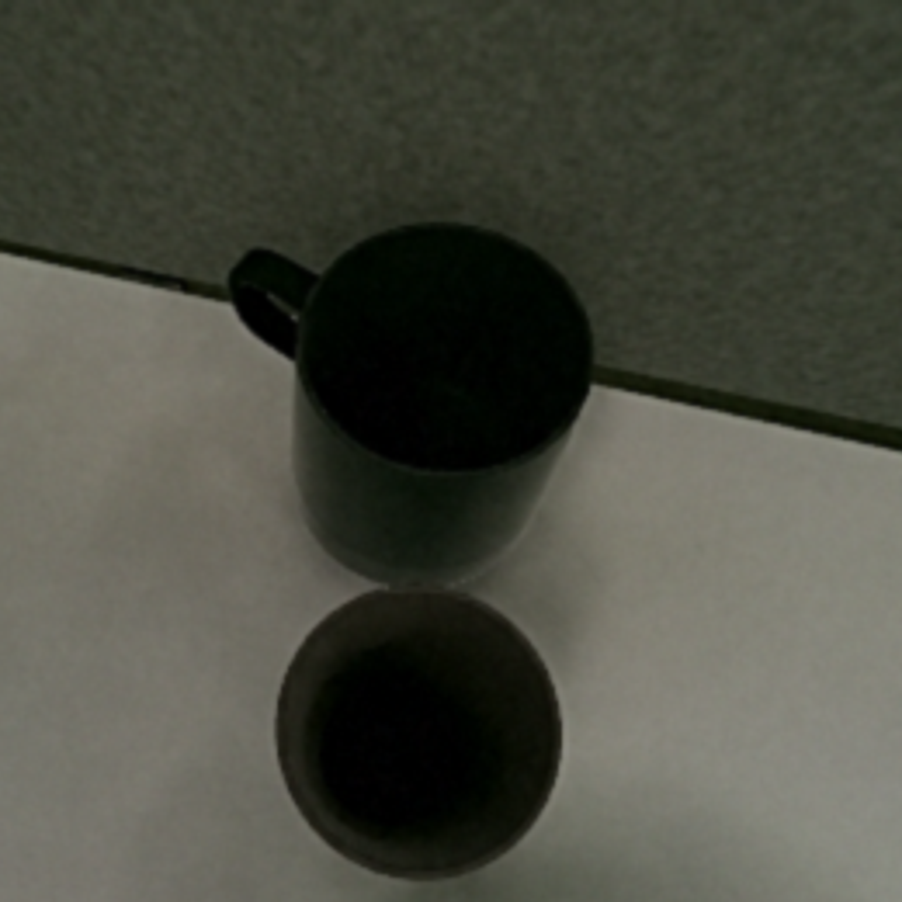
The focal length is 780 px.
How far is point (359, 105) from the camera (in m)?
0.29
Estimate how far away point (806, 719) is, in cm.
35.0
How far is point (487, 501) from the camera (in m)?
0.27
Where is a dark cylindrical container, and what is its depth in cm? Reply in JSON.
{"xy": [445, 449], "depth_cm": 39.0}
